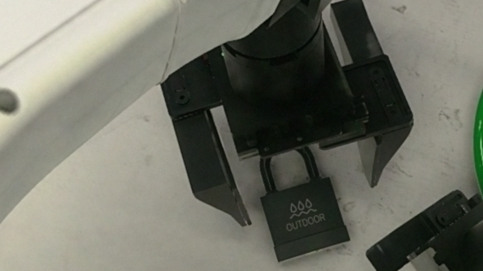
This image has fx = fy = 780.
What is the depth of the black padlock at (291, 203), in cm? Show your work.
Real size ≈ 5.4 cm
Edges: (264, 212), (334, 191)
Size in pixels = √((334 - 264)² + (212 - 191)²) = 73 px
Depth = focal length · real size / size in pixels = 780 · 5.4 / 73 = 57.7 cm
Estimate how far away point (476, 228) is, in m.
0.444
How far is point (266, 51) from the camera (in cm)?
40.1
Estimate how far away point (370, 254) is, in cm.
44.2
